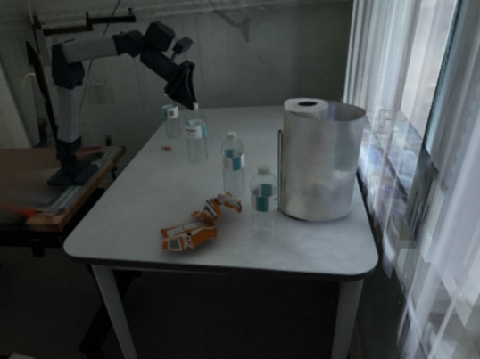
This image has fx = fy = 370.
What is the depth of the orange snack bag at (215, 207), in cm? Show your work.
Physical size ≈ 13.3 cm
Endpoints: (192, 216), (238, 199)
Size in the image = sqrt((238 - 192)^2 + (216 - 199)^2) = 49 px
Distance = focal length * physical size / size in the image = 370 * 13.3 / 49 = 100.4 cm
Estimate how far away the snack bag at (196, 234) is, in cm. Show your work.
Physical size ≈ 13.8 cm
Endpoints: (162, 241), (216, 231)
Size in the image = sqrt((216 - 162)^2 + (241 - 231)^2) = 55 px
Distance = focal length * physical size / size in the image = 370 * 13.8 / 55 = 92.8 cm
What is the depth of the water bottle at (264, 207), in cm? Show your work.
Physical size ≈ 6.2 cm
Endpoints: (250, 207), (277, 207)
Size in the image = 277 - 250 = 27 px
Distance = focal length * physical size / size in the image = 370 * 6.2 / 27 = 85.0 cm
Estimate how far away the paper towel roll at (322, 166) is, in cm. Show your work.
Physical size ≈ 29.9 cm
Endpoints: (320, 220), (325, 99)
Size in the image = sqrt((325 - 320)^2 + (220 - 99)^2) = 121 px
Distance = focal length * physical size / size in the image = 370 * 29.9 / 121 = 91.4 cm
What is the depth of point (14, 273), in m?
2.144
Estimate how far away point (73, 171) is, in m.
1.364
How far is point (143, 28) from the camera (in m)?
2.057
